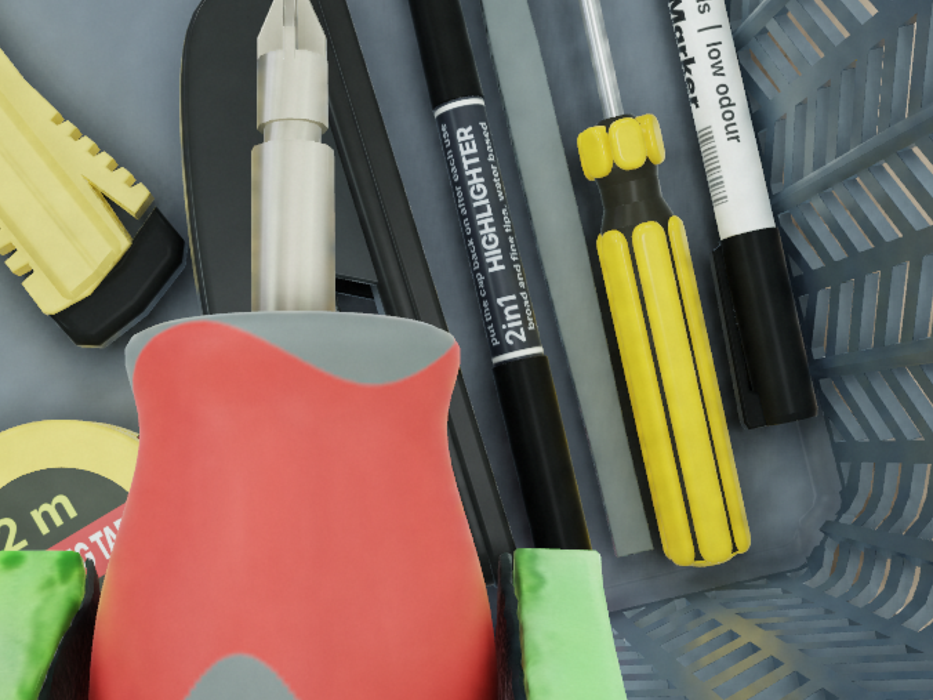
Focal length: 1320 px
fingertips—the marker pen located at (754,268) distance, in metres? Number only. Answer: 0.163
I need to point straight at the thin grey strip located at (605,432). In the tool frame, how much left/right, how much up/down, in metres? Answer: right by 0.053; down by 0.053
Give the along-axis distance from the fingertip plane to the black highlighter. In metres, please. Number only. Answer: 0.129
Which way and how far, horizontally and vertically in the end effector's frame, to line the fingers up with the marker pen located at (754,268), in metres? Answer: right by 0.080; down by 0.020
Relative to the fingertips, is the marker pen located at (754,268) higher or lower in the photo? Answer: higher
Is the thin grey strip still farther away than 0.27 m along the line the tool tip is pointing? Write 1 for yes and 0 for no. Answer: 0
